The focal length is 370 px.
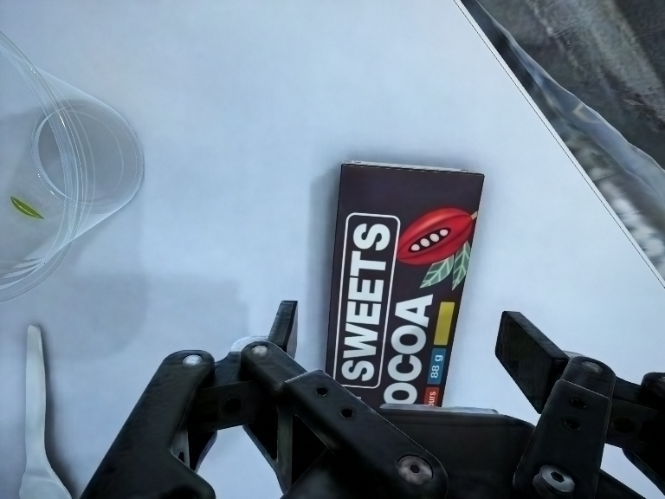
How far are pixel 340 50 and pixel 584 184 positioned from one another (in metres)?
0.14

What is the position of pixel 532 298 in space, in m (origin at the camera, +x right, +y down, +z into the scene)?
(0.108, 0.027, 0.198)

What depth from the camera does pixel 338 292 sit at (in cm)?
17.7

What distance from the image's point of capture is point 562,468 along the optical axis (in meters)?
0.07

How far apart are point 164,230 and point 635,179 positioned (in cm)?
24.5

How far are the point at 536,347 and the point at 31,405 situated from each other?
26.9 cm

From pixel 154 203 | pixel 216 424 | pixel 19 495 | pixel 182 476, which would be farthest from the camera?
pixel 19 495

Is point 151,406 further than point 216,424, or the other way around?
point 216,424

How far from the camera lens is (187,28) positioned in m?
0.17

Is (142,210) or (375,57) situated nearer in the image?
(375,57)

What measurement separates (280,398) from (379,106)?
0.14 metres

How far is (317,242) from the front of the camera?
0.19 metres

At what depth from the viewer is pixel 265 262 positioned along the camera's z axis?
0.641 feet

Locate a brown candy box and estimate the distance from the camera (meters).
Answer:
(419, 294), 0.175 meters

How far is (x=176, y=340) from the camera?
0.21 m

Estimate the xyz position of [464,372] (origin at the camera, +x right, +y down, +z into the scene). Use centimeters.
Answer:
(7.7, 7.2, 21.2)

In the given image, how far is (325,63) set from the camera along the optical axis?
6.60 inches

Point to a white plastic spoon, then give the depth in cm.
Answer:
(38,480), 23.3 cm

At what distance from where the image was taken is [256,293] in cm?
20.0
